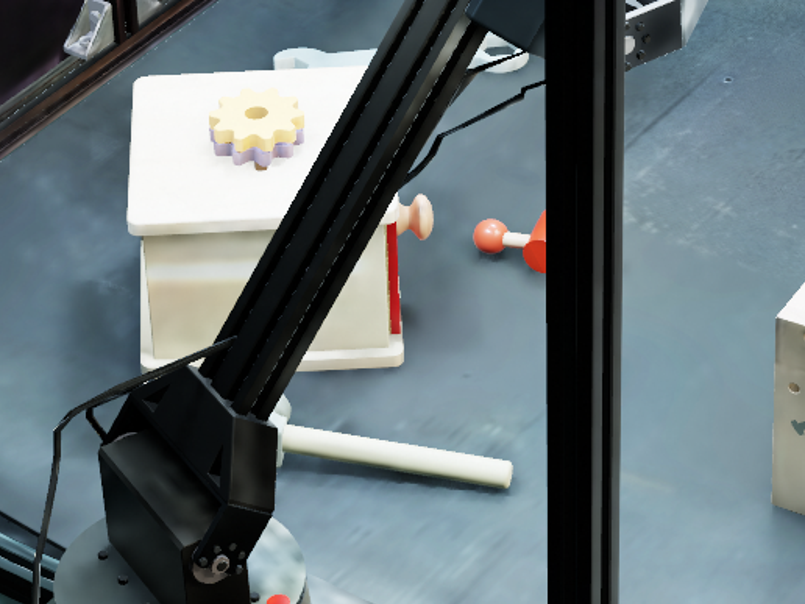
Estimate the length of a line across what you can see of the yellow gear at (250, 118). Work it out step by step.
Physical size ≈ 5.4 cm
Opposite edges: (209, 121), (304, 116)
Size in the image = √((304 - 209)² + (121 - 116)²) = 95 px
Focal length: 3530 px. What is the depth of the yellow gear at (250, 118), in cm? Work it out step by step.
Distance = focal length · physical size / size in the image = 3530 · 5.4 / 95 = 200.7 cm
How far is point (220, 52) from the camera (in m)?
2.29
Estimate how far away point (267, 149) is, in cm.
197.6
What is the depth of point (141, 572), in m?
1.71
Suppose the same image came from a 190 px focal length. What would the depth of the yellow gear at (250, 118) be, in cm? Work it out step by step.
Distance = focal length · physical size / size in the image = 190 · 5.4 / 95 = 10.8 cm
